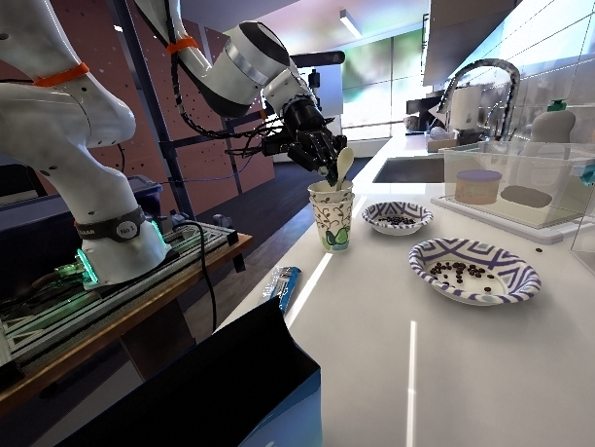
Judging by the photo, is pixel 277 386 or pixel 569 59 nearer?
pixel 277 386

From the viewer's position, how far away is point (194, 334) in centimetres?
143.3

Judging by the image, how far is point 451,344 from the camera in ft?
0.846

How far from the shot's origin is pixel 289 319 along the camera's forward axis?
322 mm

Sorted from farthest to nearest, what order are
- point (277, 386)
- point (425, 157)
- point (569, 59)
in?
point (425, 157) > point (569, 59) > point (277, 386)

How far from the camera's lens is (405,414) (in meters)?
0.209

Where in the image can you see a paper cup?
[331, 235]

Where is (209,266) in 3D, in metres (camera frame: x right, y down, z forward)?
(-0.237, 0.111, 0.623)

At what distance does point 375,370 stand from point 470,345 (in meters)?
0.112

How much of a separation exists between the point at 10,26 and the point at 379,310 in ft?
2.275

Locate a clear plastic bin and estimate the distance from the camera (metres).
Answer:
(572, 170), 0.347 metres

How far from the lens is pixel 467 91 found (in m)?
1.186

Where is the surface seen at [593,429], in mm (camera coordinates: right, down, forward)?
(234, 161, 182)

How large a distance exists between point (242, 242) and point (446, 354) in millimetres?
579

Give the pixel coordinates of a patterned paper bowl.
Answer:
(514, 280)

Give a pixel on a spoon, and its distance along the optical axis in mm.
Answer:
(345,159), 363 mm

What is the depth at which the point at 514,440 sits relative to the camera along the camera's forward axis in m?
0.183

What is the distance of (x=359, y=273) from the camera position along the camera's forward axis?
1.283 feet

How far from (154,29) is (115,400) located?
1540 millimetres

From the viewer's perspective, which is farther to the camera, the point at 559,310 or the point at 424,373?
the point at 559,310

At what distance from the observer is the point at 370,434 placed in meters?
0.200
